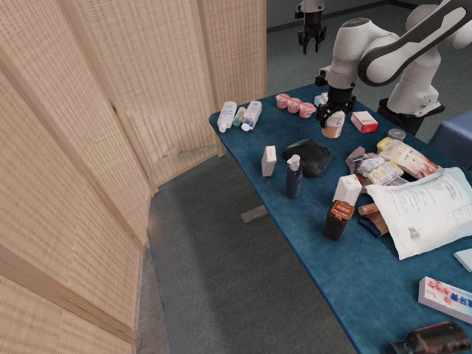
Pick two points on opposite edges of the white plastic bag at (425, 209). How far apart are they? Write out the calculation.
Real size ≈ 19.6 cm
Endpoints: (415, 181), (438, 247)
Size in the image = √((438 − 415)² + (247 − 181)²) = 70 px
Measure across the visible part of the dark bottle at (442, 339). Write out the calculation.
Real size ≈ 11.7 cm
Endpoints: (411, 347), (466, 333)
Size in the image = √((466 − 411)² + (347 − 333)²) = 57 px
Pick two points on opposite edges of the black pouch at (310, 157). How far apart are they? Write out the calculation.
Real size ≈ 16.0 cm
Endpoints: (294, 143), (324, 169)
Size in the image = √((324 − 294)² + (169 − 143)²) = 40 px
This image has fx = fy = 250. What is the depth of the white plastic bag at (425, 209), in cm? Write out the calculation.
Distance from the camera = focal length × real size / size in the image = 250 × 19.6 / 70 = 70.0 cm
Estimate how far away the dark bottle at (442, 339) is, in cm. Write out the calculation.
Distance from the camera = focal length × real size / size in the image = 250 × 11.7 / 57 = 51.3 cm
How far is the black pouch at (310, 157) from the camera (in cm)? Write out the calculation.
Distance from the camera = focal length × real size / size in the image = 250 × 16.0 / 40 = 100.0 cm
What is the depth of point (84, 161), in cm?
106.9
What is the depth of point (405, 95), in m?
1.079
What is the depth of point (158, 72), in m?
1.459
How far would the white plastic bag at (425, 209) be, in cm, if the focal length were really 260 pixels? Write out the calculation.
Distance from the camera = focal length × real size / size in the image = 260 × 19.6 / 70 = 72.8 cm
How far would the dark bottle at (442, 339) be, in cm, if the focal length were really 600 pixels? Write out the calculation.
Distance from the camera = focal length × real size / size in the image = 600 × 11.7 / 57 = 123.2 cm
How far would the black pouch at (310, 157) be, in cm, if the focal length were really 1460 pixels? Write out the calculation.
Distance from the camera = focal length × real size / size in the image = 1460 × 16.0 / 40 = 584.0 cm
